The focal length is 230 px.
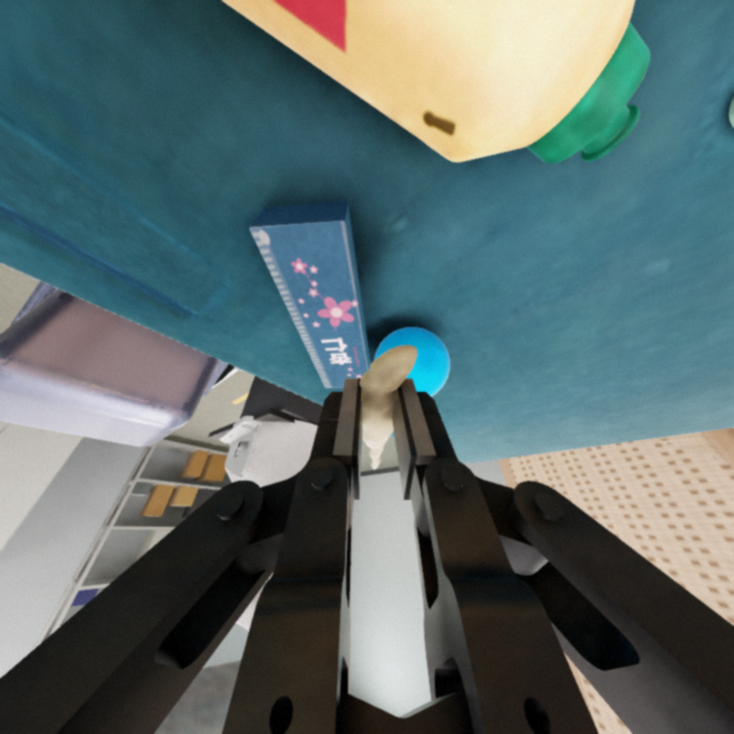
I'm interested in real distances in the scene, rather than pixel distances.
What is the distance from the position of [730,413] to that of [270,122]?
64.8 cm

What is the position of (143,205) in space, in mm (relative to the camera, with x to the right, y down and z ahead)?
(-126, -91, 129)

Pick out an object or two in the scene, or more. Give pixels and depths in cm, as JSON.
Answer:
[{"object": "long beige stick", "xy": [375, 417], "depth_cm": 9.3}, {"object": "blue patterned box", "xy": [324, 266], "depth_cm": 13.0}]

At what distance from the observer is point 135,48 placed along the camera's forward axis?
0.086 metres

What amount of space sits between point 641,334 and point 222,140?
339 mm

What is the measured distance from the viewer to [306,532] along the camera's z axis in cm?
4.4

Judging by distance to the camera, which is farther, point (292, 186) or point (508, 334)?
point (508, 334)

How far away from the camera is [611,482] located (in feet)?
1.865

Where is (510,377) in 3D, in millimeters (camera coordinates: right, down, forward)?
(167, 12, 267)

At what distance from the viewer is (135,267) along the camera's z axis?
6.30 inches

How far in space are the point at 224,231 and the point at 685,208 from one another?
26.3 centimetres

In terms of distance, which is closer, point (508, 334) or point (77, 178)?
point (77, 178)

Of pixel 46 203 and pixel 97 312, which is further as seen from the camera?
pixel 97 312

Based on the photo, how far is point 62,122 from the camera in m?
0.103

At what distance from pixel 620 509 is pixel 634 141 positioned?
0.783m

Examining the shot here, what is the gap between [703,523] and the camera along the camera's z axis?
445 mm

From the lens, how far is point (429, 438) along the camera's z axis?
6.4cm

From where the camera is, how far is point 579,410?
337 millimetres
